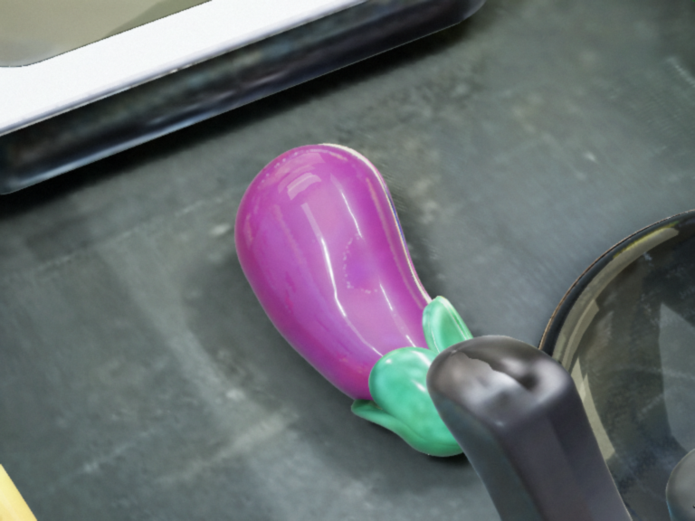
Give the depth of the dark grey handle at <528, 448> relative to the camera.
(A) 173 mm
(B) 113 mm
(A)
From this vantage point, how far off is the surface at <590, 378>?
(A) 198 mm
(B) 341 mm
(B)
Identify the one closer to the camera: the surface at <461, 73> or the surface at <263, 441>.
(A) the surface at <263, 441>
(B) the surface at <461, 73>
(A)
